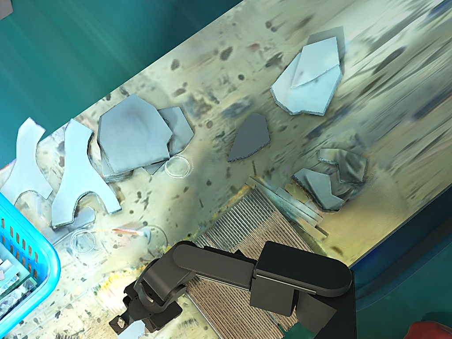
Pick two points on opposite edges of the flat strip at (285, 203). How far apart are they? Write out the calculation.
True size ≈ 17.2 cm
Opposite edges: (249, 177), (315, 225)
Size in the image = √((315 - 249)² + (225 - 177)²) = 82 px
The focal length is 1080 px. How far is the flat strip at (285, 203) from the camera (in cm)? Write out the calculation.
Distance = focal length × true size / size in the image = 1080 × 17.2 / 82 = 226.5 cm
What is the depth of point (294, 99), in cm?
231.5
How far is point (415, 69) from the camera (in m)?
2.376
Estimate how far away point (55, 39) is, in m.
3.354
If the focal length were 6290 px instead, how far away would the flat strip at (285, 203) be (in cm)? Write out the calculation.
Distance = focal length × true size / size in the image = 6290 × 17.2 / 82 = 1319.4 cm
